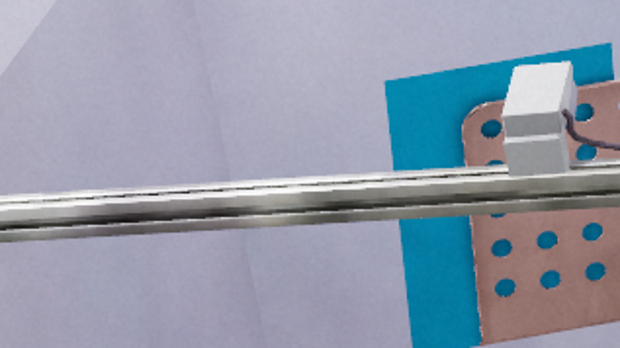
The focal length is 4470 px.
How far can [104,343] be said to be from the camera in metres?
4.305

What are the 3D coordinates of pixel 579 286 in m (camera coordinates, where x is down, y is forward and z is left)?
(0.105, 4.163, -0.251)

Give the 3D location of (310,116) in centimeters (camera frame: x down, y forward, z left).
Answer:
(-6.0, 467.1, 0.0)

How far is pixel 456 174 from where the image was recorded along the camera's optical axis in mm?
3517

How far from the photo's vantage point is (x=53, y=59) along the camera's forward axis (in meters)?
4.226

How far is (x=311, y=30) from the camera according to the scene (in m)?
4.630

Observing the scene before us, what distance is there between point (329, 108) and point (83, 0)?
1.412 ft

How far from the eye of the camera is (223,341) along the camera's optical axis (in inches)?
183.33

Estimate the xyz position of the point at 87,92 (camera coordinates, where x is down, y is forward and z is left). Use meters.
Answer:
(-0.078, 4.309, 0.214)

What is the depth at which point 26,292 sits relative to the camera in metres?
4.110

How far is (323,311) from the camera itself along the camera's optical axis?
4764 millimetres

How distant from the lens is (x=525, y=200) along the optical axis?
348.5cm

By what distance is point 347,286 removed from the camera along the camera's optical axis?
474.5 centimetres
